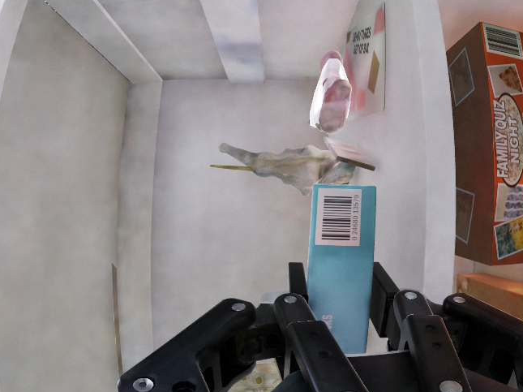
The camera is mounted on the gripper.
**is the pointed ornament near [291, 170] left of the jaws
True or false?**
true

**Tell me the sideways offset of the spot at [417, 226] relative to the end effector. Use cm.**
From here, 5.6 cm right.

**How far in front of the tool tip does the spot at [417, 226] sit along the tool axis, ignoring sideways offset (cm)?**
Around 3.2 cm forward.

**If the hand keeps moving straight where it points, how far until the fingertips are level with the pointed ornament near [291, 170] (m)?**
0.241 m forward.

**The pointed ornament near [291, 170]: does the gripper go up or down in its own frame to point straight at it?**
Move up.

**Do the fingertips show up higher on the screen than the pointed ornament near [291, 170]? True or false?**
False.

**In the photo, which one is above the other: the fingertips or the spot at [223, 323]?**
In the photo, the fingertips are above the spot at [223, 323].

